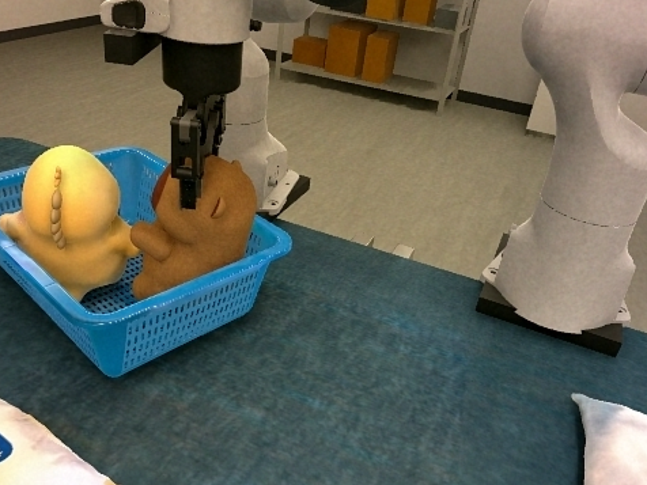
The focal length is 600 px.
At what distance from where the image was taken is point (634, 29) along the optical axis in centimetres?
59.9

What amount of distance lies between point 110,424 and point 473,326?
0.446 metres

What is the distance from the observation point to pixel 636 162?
2.151 ft

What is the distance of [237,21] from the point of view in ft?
1.713

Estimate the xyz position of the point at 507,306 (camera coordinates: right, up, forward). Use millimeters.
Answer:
(232, -81, 773)

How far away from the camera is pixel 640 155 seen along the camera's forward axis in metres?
0.656

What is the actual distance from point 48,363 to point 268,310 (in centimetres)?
25.7

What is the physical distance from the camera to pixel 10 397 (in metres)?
0.570

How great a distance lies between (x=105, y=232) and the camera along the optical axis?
647mm

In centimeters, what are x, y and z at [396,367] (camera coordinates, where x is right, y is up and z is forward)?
(8.1, -14.0, 68.1)

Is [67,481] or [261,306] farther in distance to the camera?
[261,306]

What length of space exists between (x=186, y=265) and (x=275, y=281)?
182 mm

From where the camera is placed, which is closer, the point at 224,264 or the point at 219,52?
the point at 219,52

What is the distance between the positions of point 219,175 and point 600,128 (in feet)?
1.314

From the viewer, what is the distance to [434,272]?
0.869m

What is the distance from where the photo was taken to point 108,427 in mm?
555
